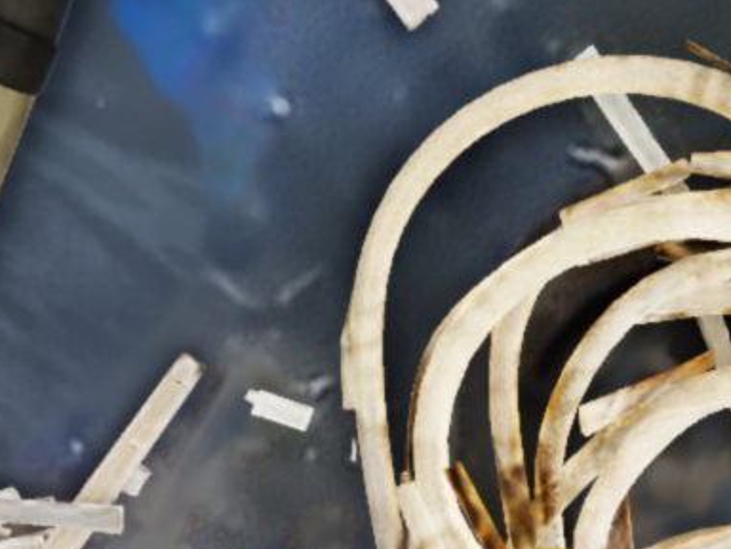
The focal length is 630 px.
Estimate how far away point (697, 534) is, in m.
0.19
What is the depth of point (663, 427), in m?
0.16
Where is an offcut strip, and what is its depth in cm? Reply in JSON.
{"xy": [141, 429], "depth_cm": 19.3}
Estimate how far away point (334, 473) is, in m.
0.20
